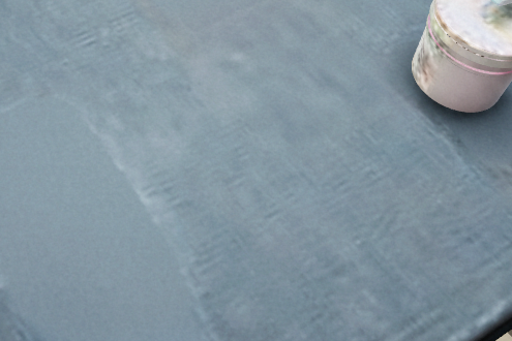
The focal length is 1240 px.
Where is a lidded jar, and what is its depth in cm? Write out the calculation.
Location: (431, 58)
Edge pixels: (416, 50), (503, 92)
Apparent span = sqrt((503 - 416)**2 + (92 - 50)**2) = 97 px
Actual span ~ 4.6 cm
Distance from the camera = focal length * actual span / apparent span = 1240 * 4.6 / 97 = 58.8 cm
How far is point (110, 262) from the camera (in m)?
0.52
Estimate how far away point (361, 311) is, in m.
0.52
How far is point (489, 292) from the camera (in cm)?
53.6
